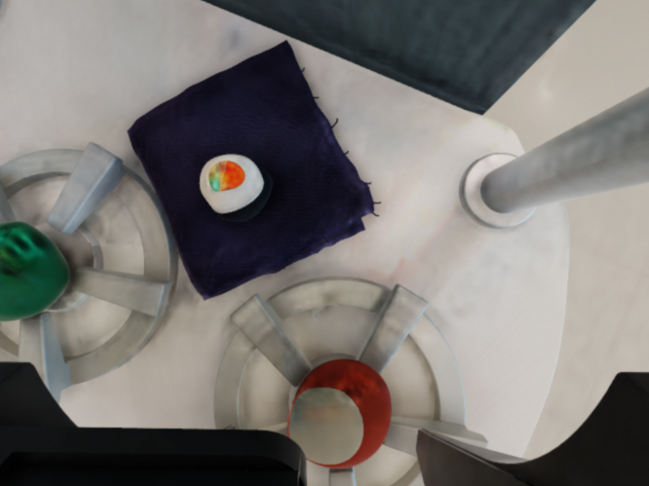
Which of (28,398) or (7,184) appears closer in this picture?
(28,398)

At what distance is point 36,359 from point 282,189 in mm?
148

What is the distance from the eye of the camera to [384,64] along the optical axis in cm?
19.5

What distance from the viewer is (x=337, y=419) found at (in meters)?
0.157

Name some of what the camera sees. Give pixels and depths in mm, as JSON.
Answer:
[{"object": "green toy vegetable", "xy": [18, 278], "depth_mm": 157}, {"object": "sushi roll", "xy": [239, 201], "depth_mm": 166}, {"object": "purple cloth", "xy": [286, 115], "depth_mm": 192}]

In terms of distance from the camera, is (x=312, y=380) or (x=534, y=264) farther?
(x=534, y=264)

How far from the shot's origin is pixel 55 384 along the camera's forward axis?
18.3cm

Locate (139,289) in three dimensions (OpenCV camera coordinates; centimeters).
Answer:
(-9.1, 2.3, 17.7)

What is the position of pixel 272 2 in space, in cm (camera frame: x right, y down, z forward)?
(-2.8, -13.2, 18.9)

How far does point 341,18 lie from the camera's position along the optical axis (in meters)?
0.172

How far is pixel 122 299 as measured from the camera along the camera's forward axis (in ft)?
0.581

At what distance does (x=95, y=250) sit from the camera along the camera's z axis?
195 millimetres

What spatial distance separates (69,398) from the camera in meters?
0.203

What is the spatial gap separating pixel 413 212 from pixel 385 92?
0.228 feet

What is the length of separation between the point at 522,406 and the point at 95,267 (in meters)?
0.239

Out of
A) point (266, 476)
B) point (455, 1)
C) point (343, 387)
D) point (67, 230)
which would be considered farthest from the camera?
point (67, 230)

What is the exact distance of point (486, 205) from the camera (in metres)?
0.182

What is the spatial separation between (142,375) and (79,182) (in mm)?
108
